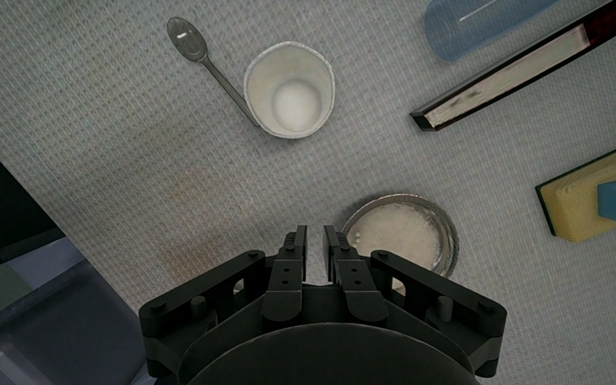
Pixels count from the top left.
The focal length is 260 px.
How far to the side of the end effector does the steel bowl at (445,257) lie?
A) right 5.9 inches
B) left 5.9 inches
A)
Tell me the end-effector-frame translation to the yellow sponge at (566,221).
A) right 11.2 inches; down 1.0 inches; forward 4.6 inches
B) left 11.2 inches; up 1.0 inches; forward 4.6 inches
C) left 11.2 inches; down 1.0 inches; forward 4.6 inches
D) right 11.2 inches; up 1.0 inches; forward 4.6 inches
A)
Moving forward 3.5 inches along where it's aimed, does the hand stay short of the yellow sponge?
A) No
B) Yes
B)
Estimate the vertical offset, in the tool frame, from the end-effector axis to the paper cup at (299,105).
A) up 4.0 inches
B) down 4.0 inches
A)
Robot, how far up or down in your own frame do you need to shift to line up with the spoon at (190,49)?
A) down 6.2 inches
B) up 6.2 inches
B)
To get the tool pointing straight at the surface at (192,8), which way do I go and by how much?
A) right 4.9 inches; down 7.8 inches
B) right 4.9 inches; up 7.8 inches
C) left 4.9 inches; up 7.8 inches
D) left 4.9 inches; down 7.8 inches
C)
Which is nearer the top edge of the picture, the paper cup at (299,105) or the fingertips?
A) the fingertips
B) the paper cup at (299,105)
B)
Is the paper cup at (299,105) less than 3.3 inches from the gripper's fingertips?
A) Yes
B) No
B)
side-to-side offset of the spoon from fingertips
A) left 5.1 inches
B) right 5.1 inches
A)
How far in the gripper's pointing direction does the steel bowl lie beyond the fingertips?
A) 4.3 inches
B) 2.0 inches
A)
